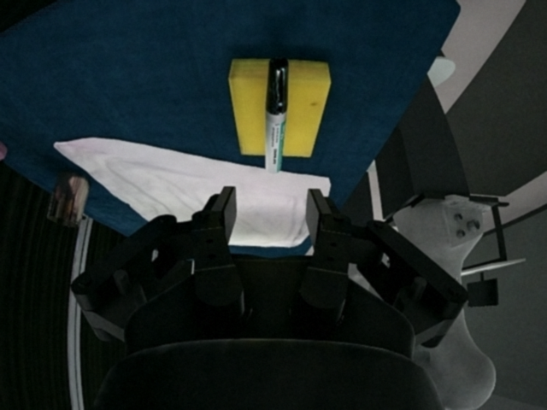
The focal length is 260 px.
distance from the metal cup at x=63, y=211 to pixel x=194, y=210 (cm) ... 24.4
the metal cup at x=63, y=211 distance from viewpoint (cm) ... 30.2
camera-to-pixel x=458, y=302 distance (cm) ... 6.4
camera depth of pixel x=281, y=289 (cm) ... 7.4
